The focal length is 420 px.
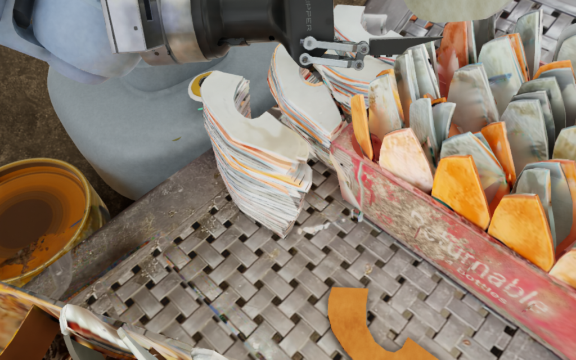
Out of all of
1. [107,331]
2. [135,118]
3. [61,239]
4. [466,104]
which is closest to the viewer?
[107,331]

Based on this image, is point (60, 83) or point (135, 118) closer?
point (135, 118)

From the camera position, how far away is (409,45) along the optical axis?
0.346 meters

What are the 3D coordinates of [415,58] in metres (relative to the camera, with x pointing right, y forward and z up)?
(0.157, 0.519, 0.150)

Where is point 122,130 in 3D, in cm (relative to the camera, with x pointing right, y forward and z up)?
(-33.9, 85.9, 10.1)

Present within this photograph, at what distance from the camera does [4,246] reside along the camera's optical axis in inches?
32.00

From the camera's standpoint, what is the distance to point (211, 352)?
31.4cm

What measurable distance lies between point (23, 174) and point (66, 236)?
20.9 cm

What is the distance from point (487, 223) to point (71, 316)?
0.404 meters

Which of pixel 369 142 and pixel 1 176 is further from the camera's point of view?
pixel 1 176

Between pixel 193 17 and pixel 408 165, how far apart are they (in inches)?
10.90

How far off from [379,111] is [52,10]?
357mm

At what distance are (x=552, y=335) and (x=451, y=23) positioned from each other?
1.322 ft

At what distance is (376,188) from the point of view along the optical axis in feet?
1.712

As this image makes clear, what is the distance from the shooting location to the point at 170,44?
13.58 inches

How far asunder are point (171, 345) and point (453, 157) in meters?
0.330

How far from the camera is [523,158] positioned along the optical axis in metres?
0.499

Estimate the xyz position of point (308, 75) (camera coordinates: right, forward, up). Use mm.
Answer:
(34, 691, 172)

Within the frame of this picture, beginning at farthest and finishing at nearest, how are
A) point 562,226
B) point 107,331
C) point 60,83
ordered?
point 60,83
point 562,226
point 107,331

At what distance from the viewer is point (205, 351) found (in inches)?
12.55

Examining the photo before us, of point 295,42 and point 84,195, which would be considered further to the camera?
point 84,195

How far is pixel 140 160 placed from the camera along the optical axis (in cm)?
85.5

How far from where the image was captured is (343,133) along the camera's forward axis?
53.6cm
